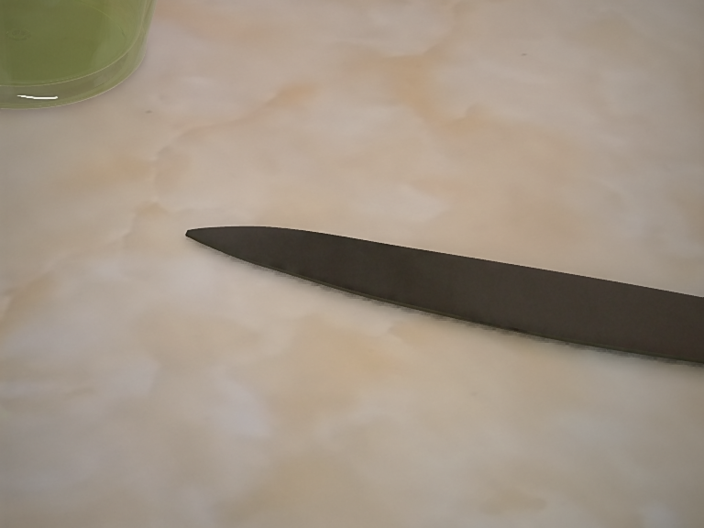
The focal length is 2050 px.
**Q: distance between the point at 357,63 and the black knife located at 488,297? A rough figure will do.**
Approximately 10 cm.

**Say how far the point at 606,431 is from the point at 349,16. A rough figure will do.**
Best guess: 17 cm.

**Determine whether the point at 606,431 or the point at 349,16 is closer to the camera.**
That would be the point at 606,431.

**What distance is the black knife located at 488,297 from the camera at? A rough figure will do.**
43 cm.

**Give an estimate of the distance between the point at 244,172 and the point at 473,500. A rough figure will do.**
They're about 11 cm apart.

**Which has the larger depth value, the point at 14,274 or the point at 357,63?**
My answer is the point at 357,63.

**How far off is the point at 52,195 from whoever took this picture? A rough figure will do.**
Looks like 45 cm.

